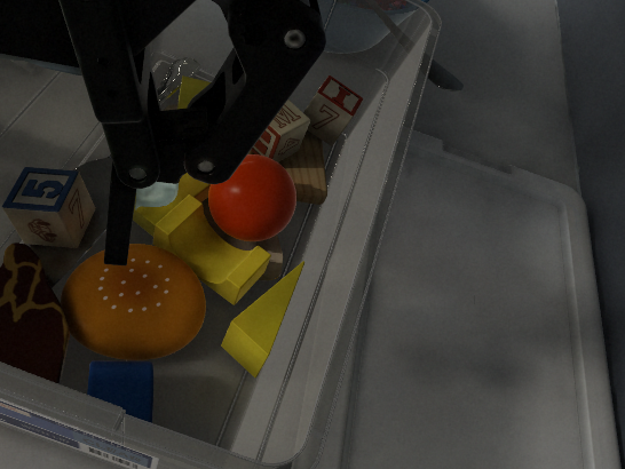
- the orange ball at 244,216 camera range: 38.1cm
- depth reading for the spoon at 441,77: 44.8cm
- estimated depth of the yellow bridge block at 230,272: 38.1cm
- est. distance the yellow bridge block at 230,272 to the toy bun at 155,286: 4.2cm
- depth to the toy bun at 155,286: 36.3cm
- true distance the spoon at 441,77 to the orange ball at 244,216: 17.1cm
